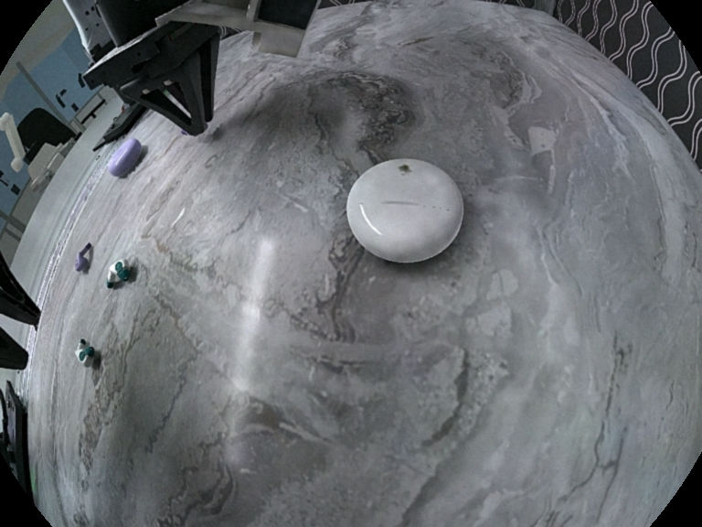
Question: The point at [218, 274] vs the point at [59, 304], which is nearer the lens?
A. the point at [218, 274]
B. the point at [59, 304]
Answer: A

Question: Is it the case that the point at [403, 340] lies farther from the camera than the point at [572, 159]?
A. No
B. Yes
Answer: A

Question: Farther one, the point at [315, 43] or the point at [582, 119]?
A. the point at [582, 119]
B. the point at [315, 43]
Answer: B

Question: Depth estimate for the point at [579, 63], please.
A. 30 centimetres
B. 17 centimetres
Answer: B

Question: Using depth, how far is the point at [582, 119] from the point at [218, 274]?
A. 57 centimetres
B. 251 centimetres
C. 27 centimetres
D. 119 centimetres
Answer: C

